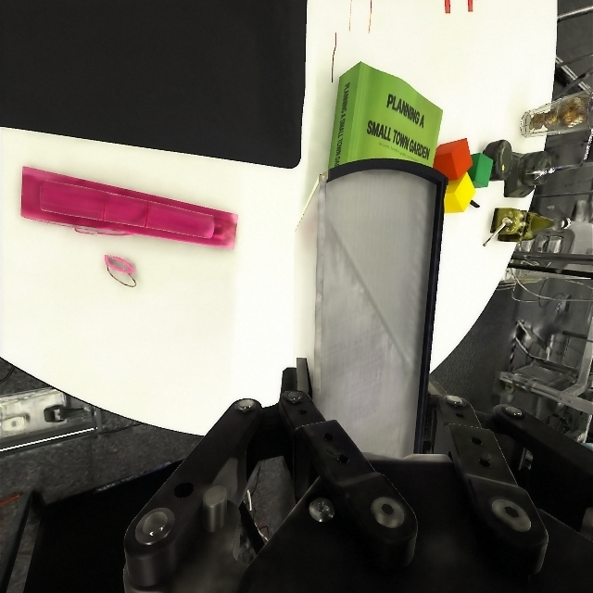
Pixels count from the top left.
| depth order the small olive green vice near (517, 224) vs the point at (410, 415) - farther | the small olive green vice near (517, 224) |
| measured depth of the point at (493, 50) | 22.7 inches |
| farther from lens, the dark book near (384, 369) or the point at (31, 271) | the point at (31, 271) |
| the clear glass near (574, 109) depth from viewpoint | 23.2 inches |
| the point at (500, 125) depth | 25.1 inches |
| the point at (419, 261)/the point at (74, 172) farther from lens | the point at (74, 172) |
